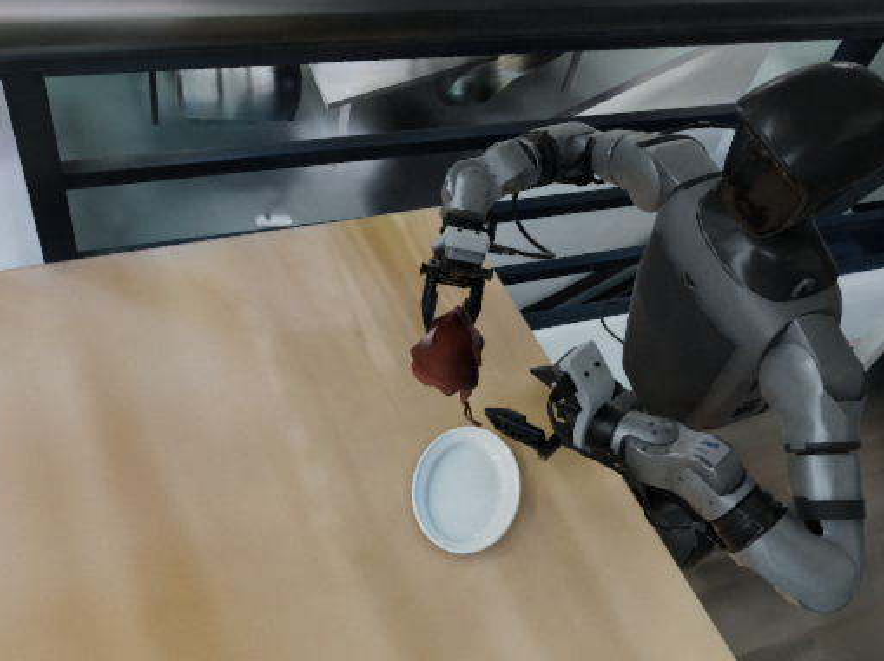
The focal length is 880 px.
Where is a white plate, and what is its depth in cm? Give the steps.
Pixel: (455, 497)
Edge pixels: (411, 490), (521, 490)
Size in pixels = 521 - 411 = 110 px
True size ≈ 13.1 cm
Depth = focal length × true size / size in pixels = 880 × 13.1 / 110 = 104.8 cm
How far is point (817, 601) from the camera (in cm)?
80.2
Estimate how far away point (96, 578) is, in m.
0.90
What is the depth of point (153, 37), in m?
1.06
